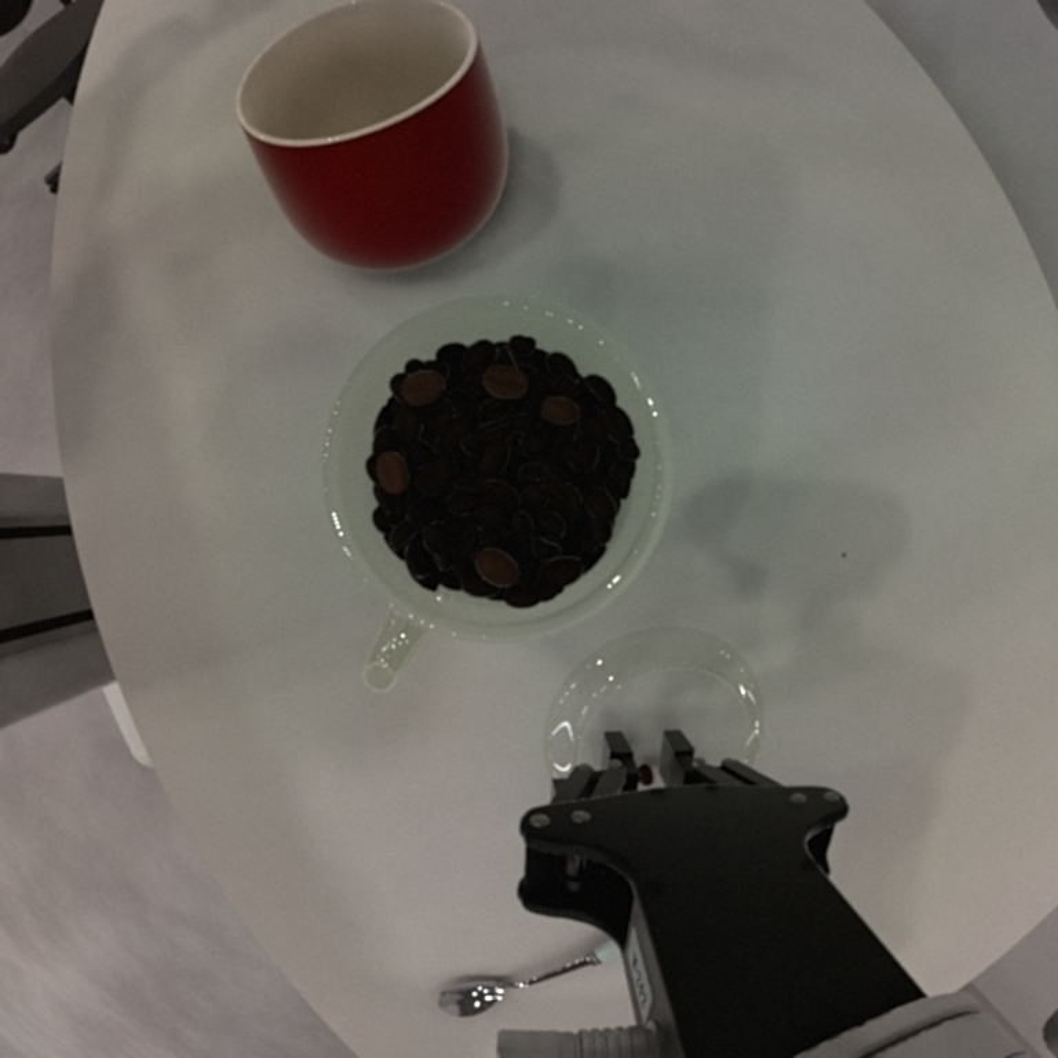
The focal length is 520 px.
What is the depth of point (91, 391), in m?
0.192
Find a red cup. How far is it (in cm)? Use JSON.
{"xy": [361, 87], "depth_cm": 15.4}
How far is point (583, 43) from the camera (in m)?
0.190
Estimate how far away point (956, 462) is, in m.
0.196
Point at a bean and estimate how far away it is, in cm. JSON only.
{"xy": [507, 571], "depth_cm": 12.8}
